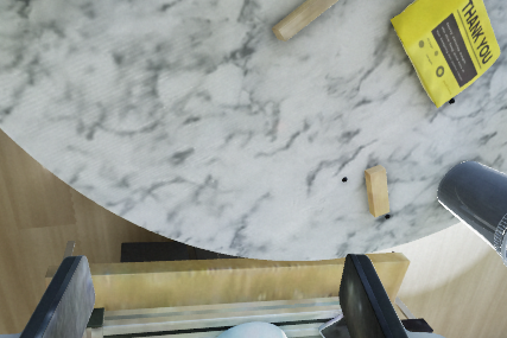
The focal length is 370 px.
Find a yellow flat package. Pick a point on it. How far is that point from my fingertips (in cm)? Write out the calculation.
Where the fingertips would meet: pixel (217, 252), depth ≈ 13.4 cm
Yellow flat package: pixel (457, 27), depth ≈ 43.5 cm
Ahead = object depth - fingertip depth = 43.5 - 13.4 = 30.1 cm
Right of the fingertips ≈ 27.3 cm
Down from the fingertips ≈ -19.6 cm
Straight-line distance = √(ahead² + right² + down²) = √(30.1² + 27.3² + (-19.6)²) = 45.1 cm
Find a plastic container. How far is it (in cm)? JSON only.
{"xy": [501, 198], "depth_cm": 46.2}
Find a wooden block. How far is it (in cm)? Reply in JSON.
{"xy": [293, 23], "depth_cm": 38.6}
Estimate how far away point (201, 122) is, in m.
0.44
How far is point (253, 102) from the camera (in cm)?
44.1
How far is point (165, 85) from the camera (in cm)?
41.1
